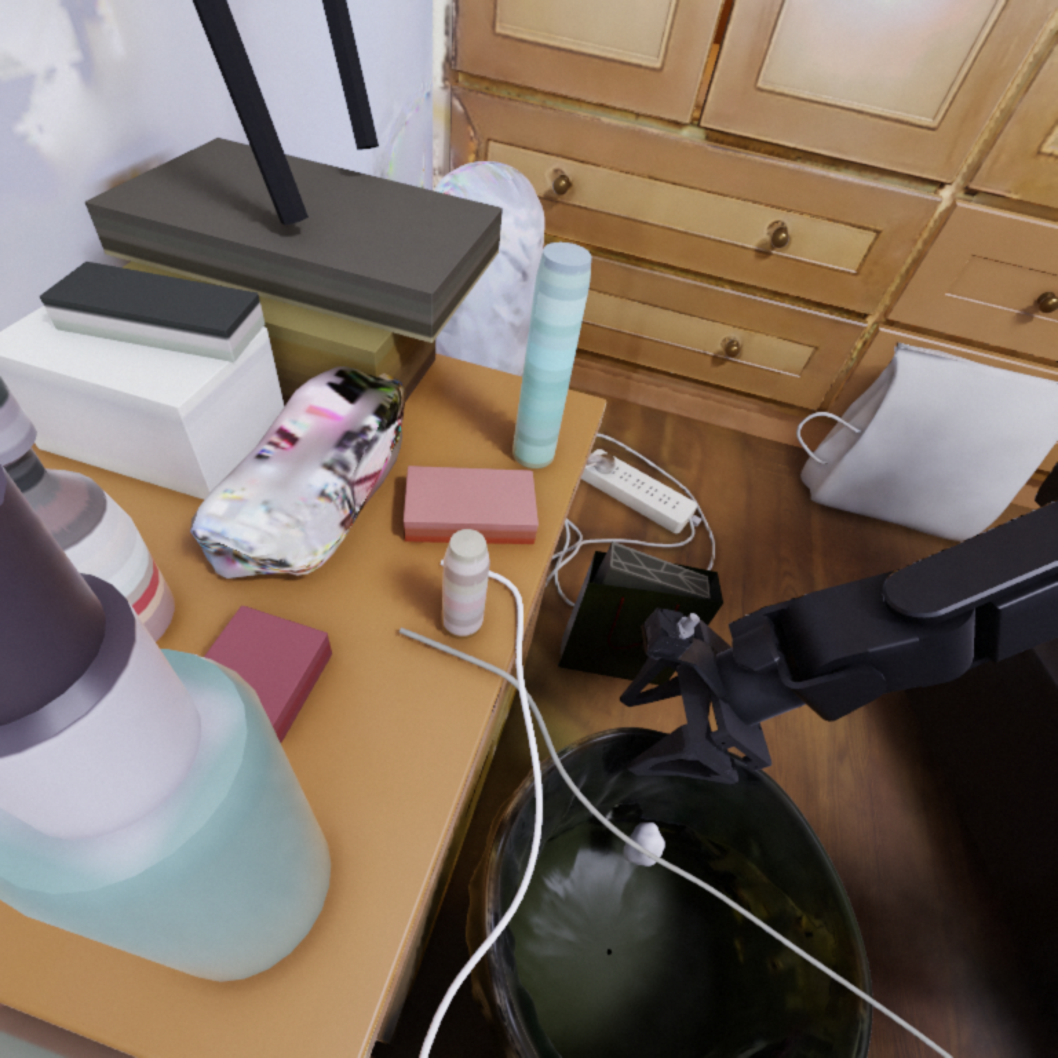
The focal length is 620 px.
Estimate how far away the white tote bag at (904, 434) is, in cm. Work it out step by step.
Actual size ~ 36.5 cm
Opposite edges: (818, 411), (1035, 469)
Size in the image = sqrt((1035 - 818)**2 + (469 - 411)**2) = 225 px
Depth = focal length * actual size / size in the image = 620 * 36.5 / 225 = 100.6 cm
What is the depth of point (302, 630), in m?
0.32
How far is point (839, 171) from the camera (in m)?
0.91
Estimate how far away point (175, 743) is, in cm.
14.0
